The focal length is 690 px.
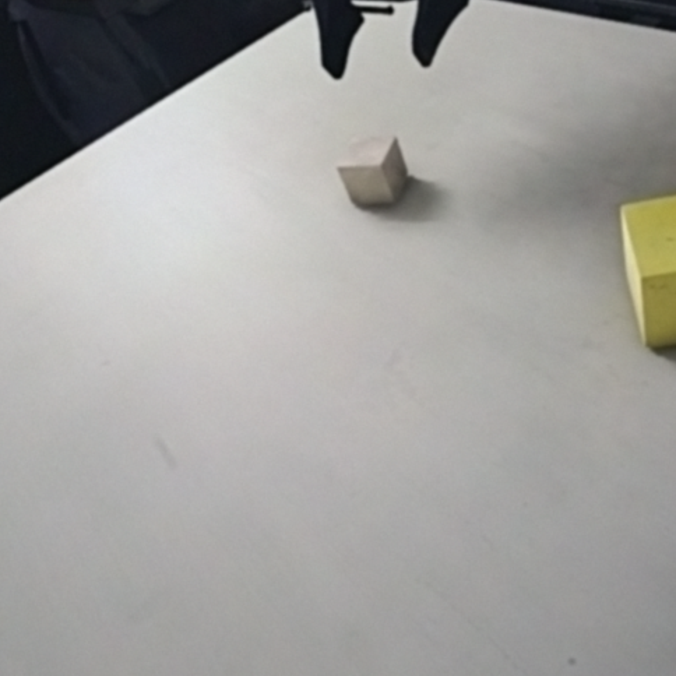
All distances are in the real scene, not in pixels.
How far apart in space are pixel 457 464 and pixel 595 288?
0.483ft

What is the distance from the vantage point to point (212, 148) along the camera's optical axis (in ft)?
2.353

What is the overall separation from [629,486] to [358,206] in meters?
0.323

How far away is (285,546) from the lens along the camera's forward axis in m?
0.390

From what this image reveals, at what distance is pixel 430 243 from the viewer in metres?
0.507

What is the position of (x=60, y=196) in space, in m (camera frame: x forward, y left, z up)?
(0.757, 0.284, 0.151)

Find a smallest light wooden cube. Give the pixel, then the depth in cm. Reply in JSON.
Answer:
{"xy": [366, 161], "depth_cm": 53.6}

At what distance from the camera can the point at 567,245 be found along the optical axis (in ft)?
1.497

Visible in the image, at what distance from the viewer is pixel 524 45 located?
0.649 m

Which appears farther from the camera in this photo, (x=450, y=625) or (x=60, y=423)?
(x=60, y=423)

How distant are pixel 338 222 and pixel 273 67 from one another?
0.335m

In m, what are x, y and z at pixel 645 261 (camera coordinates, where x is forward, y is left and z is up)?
(0.346, -0.164, 0.041)

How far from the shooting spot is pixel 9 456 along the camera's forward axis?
518 millimetres

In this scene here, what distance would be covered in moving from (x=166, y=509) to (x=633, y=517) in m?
0.267

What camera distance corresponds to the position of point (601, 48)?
1.968ft

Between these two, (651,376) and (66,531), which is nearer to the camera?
(651,376)

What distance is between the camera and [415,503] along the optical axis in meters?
0.376

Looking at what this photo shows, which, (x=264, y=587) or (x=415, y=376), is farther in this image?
(x=415, y=376)
